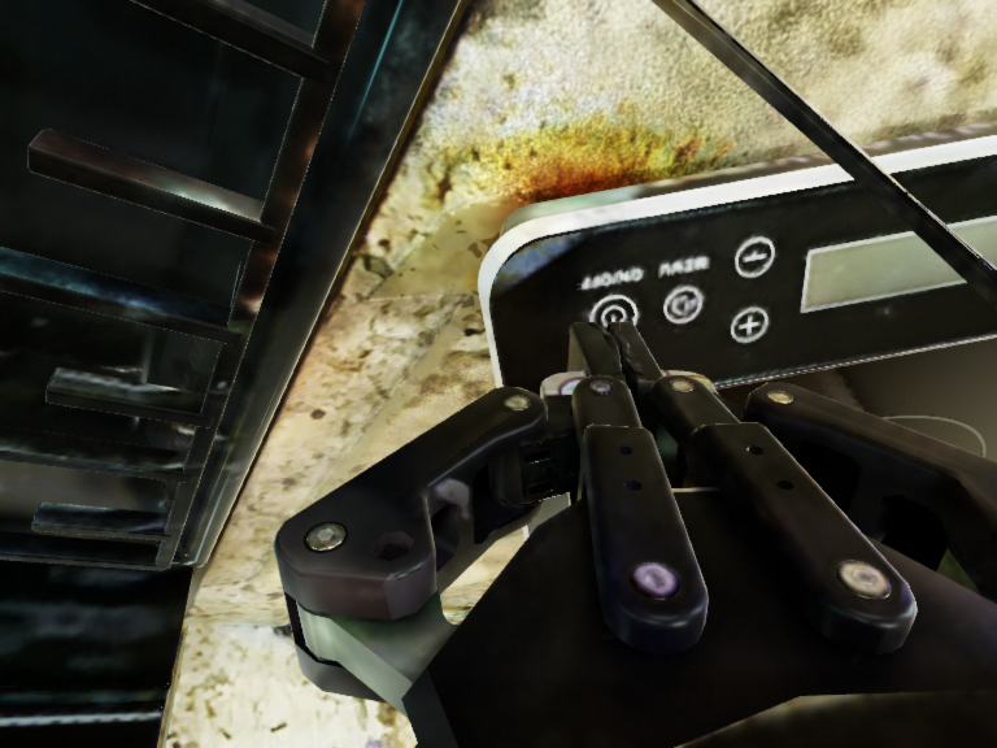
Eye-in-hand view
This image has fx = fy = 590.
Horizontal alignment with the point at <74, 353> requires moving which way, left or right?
Left.
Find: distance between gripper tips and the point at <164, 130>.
180 mm.
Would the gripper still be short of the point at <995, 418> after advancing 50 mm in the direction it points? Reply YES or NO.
YES.
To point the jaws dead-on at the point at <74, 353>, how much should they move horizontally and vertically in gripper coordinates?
Left 236 mm, down 52 mm.
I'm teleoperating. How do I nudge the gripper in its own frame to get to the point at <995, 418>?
Right 202 mm, down 70 mm, forward 76 mm.
